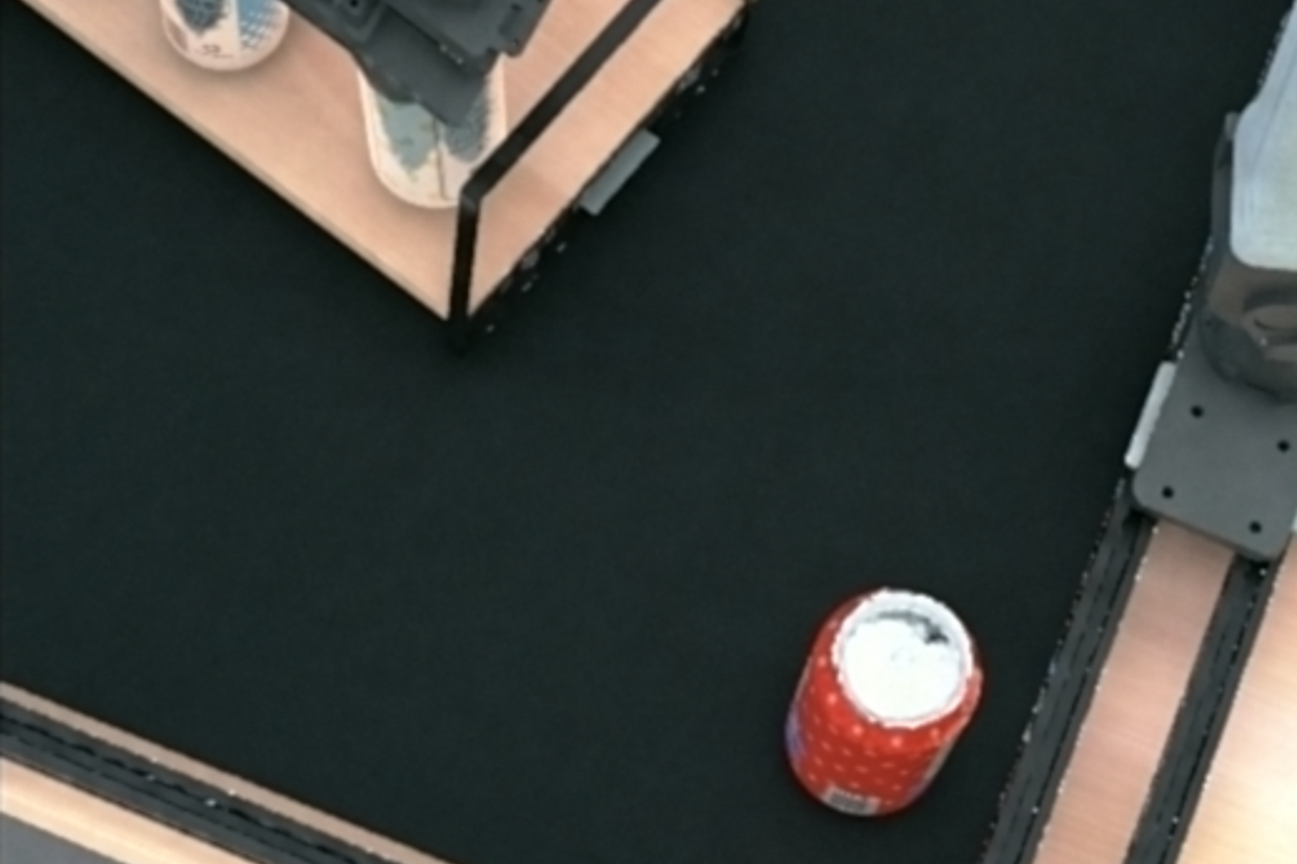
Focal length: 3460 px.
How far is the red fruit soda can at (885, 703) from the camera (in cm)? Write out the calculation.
Physical span ≈ 6.3 cm
Opposite edges: (809, 665), (954, 738)
Apparent span = sqrt((954 - 809)^2 + (738 - 665)^2) = 162 px
Depth = focal length * physical span / apparent span = 3460 * 6.3 / 162 = 134.6 cm
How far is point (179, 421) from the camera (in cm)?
146.8
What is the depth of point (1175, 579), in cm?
149.4
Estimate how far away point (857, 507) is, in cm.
148.6
